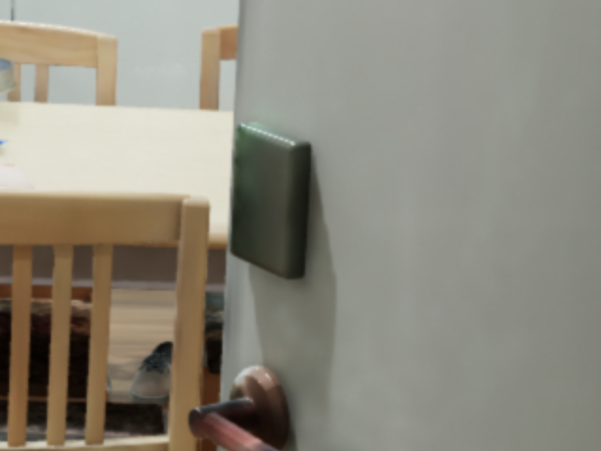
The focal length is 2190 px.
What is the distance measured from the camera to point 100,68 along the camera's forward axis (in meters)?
3.510

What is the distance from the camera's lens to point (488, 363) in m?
1.356

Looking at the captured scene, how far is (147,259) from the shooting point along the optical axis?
278.8 centimetres

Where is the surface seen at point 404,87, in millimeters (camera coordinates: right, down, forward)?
(66, -88, 1400)

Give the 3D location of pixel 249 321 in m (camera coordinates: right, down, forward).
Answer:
(-0.037, 0.069, 1.576)

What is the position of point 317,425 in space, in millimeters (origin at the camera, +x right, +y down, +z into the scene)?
(12, 138, 1518)

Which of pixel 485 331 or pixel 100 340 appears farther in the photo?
pixel 100 340

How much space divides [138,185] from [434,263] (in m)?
1.587

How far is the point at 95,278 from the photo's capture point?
8.192ft

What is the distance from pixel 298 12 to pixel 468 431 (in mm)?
313

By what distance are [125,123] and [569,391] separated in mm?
2103

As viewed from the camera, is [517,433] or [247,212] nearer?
[517,433]

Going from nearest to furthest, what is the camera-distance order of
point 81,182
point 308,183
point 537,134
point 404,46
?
1. point 537,134
2. point 404,46
3. point 308,183
4. point 81,182

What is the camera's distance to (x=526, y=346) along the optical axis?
1325mm

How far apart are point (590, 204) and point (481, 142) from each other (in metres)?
0.102

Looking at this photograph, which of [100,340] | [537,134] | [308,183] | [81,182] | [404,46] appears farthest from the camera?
[81,182]

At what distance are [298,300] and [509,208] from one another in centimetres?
24.3

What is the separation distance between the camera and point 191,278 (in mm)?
2520

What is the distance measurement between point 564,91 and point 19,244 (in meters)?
1.278

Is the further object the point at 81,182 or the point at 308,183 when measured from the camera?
the point at 81,182

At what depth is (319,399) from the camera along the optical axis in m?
1.513

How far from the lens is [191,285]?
2524 millimetres

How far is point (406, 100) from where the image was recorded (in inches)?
55.10
